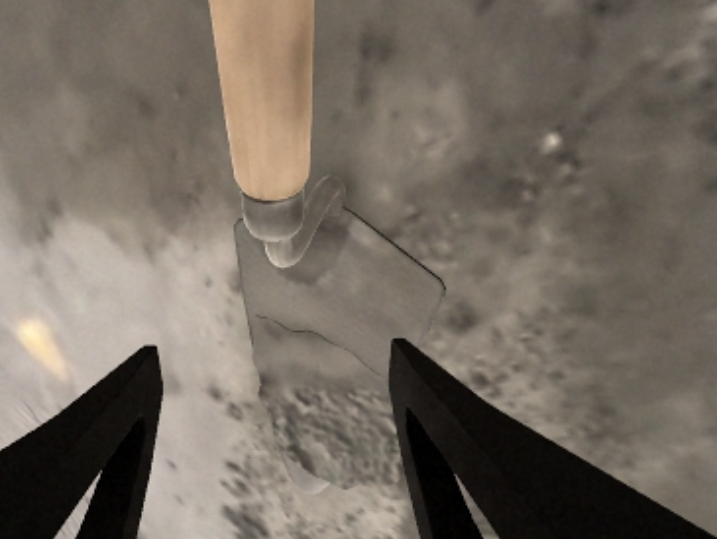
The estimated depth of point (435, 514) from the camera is 3.9 inches.
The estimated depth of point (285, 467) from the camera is 12.5 inches.
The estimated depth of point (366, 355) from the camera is 10.0 inches.
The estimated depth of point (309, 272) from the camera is 9.7 inches.
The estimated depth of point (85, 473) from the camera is 2.8 inches.
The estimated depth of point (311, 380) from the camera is 10.7 inches.
